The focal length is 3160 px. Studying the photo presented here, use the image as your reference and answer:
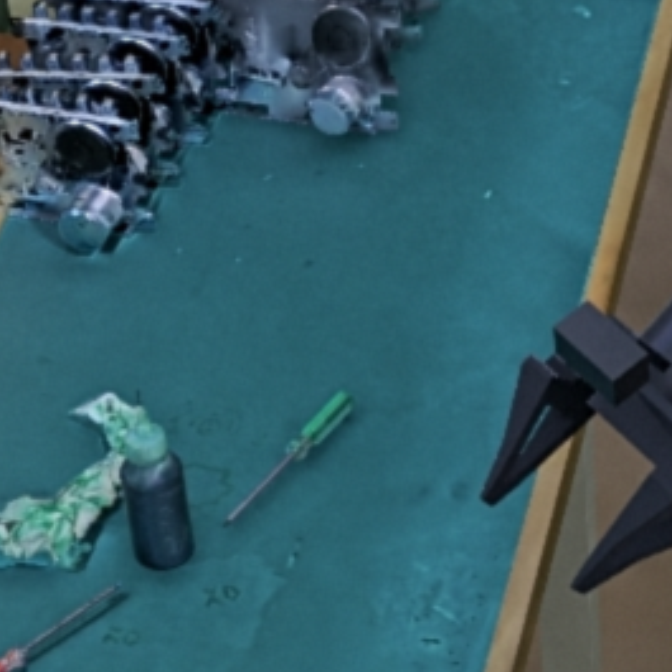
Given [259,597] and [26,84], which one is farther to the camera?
[26,84]

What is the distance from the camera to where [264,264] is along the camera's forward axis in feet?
6.363

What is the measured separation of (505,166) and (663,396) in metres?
0.482

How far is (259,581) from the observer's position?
5.637 ft

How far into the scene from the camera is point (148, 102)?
1.973 meters

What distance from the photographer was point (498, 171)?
199.5 cm

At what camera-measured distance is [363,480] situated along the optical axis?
177.6cm

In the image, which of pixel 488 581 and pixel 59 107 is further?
pixel 59 107

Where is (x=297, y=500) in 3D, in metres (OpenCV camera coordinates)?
(-0.021, 0.092, 1.768)

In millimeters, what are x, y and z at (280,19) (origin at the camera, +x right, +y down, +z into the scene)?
(-36, -202, 2034)

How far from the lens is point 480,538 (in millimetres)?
1731

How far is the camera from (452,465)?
1.780 m

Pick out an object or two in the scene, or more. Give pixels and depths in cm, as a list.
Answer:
- mechanism (69, 171): 195.3 cm
- dark bottle (155, 551): 172.0 cm
- green patterned cloth (6, 541): 174.0 cm

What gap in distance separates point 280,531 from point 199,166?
35.6cm

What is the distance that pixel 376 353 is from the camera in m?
1.864

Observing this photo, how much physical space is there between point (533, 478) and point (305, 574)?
14.5 centimetres

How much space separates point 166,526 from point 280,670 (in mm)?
108
